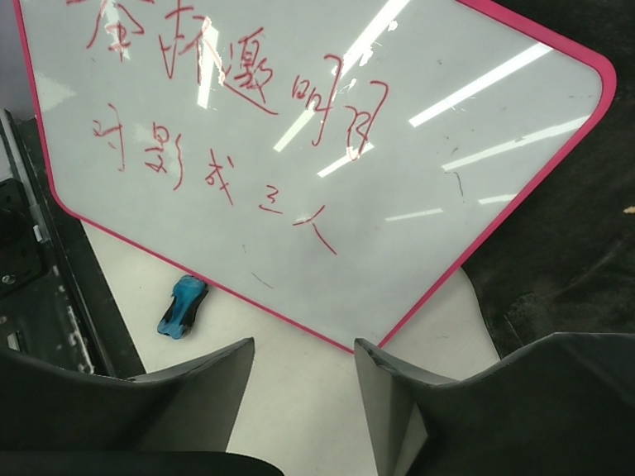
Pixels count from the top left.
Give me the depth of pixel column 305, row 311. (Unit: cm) Roughly 24.6 centimeters.
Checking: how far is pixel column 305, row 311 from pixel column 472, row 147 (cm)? Straight line: 21.3 centimeters.
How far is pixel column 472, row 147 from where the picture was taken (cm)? It's roughly 14.8 centimeters from the lens.
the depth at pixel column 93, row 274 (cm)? Depth: 31.2 centimeters.
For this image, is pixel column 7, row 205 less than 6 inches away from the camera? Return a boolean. False
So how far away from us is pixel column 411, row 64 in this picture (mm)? About 137 millimeters from the camera.
